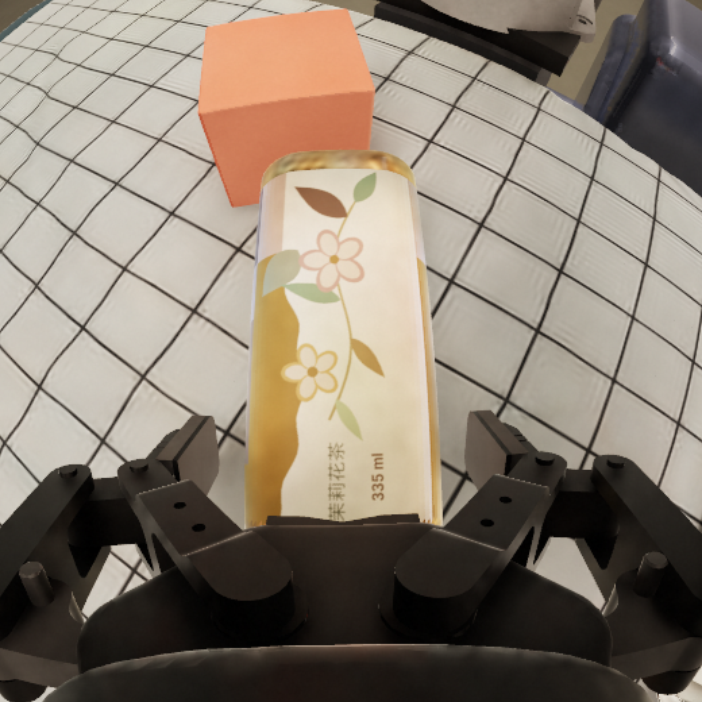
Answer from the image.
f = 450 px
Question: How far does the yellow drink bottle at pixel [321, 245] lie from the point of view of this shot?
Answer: Depth: 13.9 centimeters.

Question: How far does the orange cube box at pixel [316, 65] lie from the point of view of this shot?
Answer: Depth: 15.8 centimeters.

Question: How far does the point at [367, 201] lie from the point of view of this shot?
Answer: Depth: 14.4 centimeters.

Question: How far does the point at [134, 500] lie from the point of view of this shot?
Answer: Depth: 8.5 centimeters.

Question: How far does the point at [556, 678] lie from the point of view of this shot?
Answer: Depth: 2.3 centimeters.

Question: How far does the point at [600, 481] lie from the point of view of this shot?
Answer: Depth: 9.3 centimeters.

